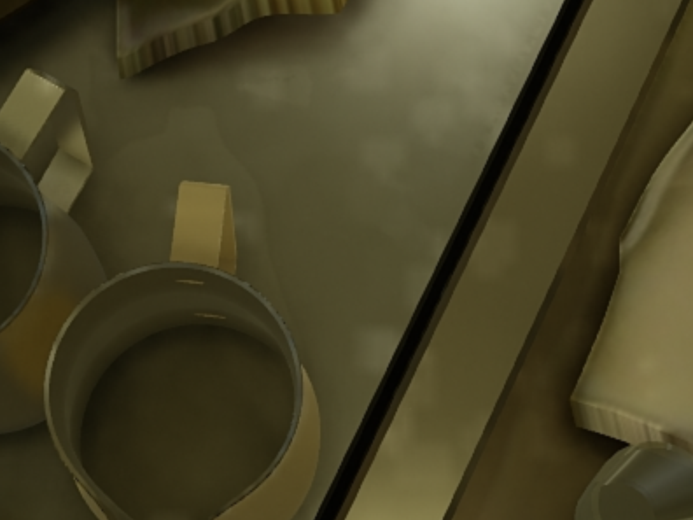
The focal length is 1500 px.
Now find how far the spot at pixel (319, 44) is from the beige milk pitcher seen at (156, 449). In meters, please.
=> 0.16 m
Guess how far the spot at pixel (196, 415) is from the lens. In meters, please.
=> 0.52 m
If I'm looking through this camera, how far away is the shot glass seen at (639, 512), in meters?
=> 0.53 m
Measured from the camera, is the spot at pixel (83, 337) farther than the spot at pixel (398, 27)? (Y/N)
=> N
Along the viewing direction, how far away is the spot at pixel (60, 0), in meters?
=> 0.57 m
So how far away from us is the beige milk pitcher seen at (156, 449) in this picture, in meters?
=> 0.52 m
